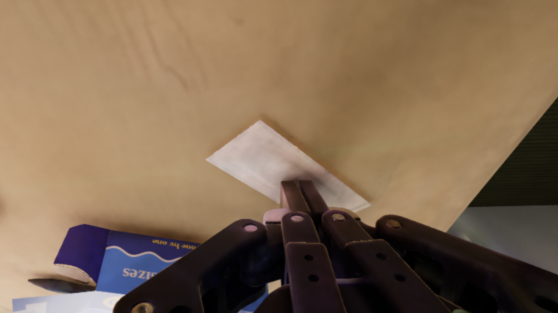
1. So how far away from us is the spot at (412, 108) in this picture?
About 0.144 m.
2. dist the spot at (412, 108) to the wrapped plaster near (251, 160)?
About 0.073 m.
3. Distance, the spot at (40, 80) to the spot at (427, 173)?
About 0.182 m.
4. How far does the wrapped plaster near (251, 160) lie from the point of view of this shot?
About 0.156 m.
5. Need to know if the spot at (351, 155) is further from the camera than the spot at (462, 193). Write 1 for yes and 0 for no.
0
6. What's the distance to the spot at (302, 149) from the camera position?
About 0.157 m.
